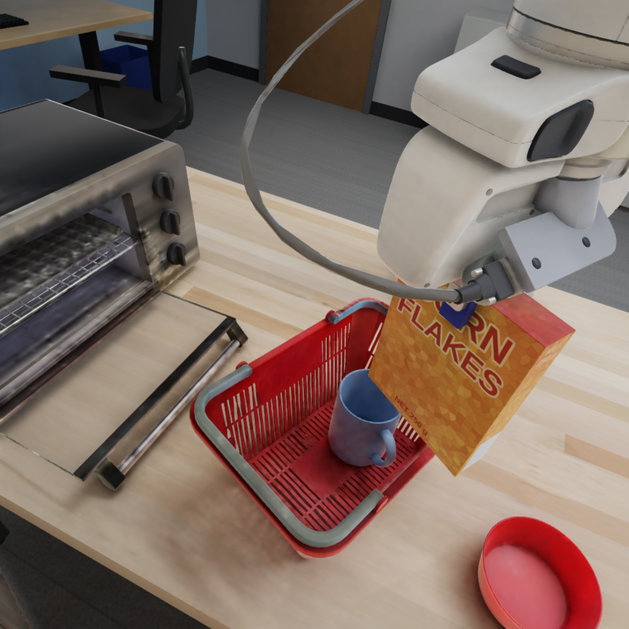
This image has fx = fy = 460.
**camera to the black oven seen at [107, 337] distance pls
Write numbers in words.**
six hundred forty-three millimetres

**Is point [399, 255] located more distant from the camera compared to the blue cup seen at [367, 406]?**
no

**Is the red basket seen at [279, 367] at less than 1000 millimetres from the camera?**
yes

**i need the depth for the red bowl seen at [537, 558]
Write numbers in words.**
five hundred nineteen millimetres

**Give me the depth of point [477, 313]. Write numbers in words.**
three hundred fifteen millimetres

